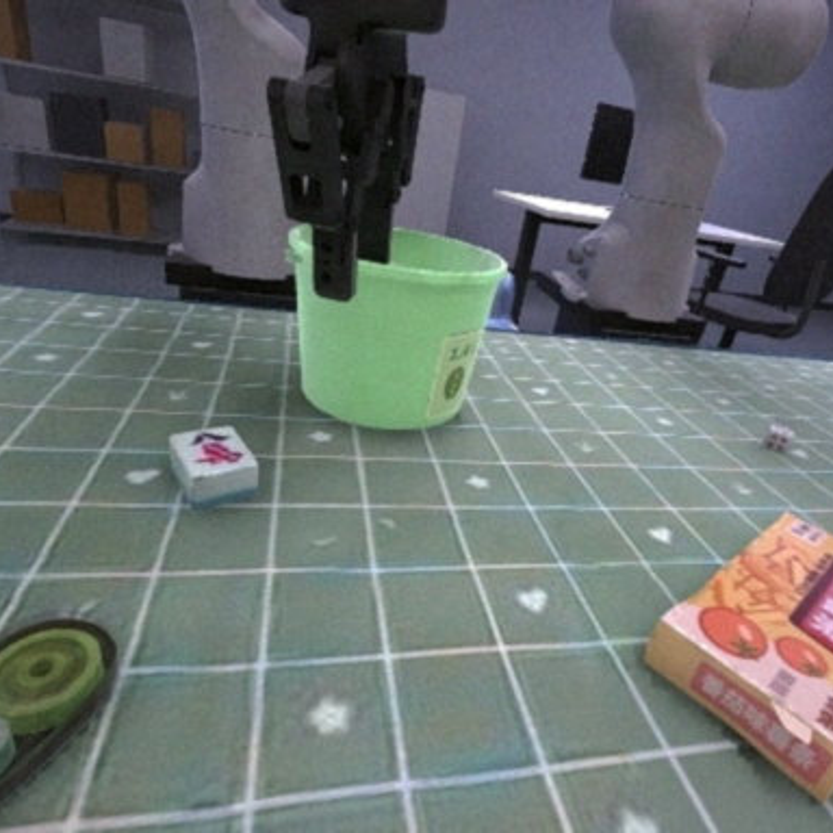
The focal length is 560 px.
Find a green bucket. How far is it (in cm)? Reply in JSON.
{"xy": [419, 322], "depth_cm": 34.1}
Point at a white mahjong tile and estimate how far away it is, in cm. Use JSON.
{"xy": [218, 476], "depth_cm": 27.3}
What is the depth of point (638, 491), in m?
0.363
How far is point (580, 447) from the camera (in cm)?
40.5
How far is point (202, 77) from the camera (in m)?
0.547
